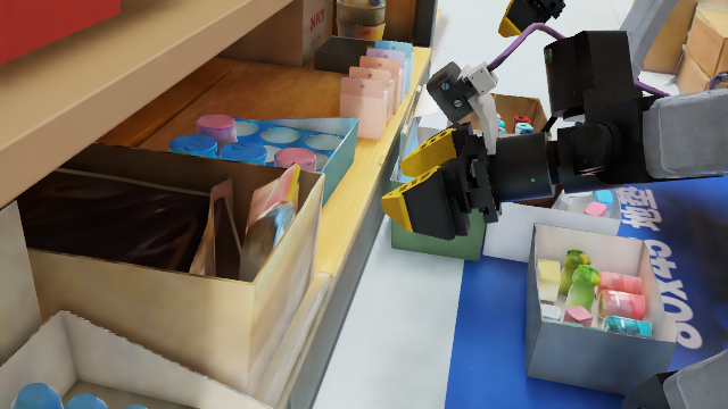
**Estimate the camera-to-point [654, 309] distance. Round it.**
approximately 73 centimeters

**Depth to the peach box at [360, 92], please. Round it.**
approximately 87 centimeters

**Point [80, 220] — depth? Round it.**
approximately 52 centimeters

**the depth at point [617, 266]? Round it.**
approximately 83 centimeters

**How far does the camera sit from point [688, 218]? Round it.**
approximately 102 centimeters

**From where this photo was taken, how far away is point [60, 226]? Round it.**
approximately 51 centimeters

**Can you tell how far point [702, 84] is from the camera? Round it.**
approximately 138 centimeters

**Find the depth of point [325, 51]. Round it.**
approximately 112 centimeters

